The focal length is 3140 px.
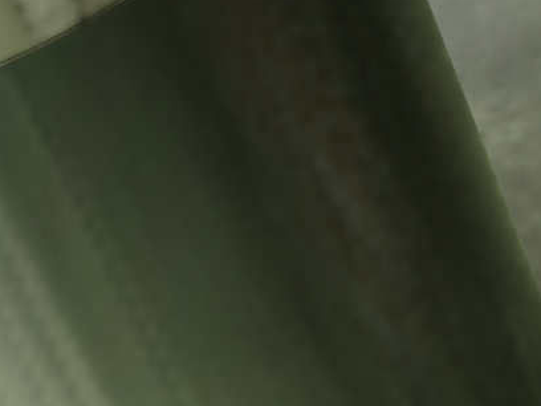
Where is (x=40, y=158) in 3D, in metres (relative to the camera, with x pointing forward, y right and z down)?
(0.321, -0.024, -0.005)

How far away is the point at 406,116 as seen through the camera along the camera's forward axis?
0.349 meters

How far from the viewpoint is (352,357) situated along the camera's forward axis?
35.0 cm

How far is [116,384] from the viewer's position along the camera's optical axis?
1.119 feet

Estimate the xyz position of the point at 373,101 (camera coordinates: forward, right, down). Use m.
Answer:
(0.343, 0.011, -0.011)

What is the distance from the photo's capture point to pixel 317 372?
348mm

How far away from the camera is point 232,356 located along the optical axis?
342 mm

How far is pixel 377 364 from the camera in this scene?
1.159 ft

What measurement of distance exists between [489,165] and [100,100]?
0.075 meters

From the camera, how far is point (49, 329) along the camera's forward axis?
1.101 ft

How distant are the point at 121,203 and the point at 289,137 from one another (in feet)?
0.066

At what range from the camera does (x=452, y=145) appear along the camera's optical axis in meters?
0.361

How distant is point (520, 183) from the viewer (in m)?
0.494

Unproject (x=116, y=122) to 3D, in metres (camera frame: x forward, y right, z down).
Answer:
(0.321, -0.016, -0.008)
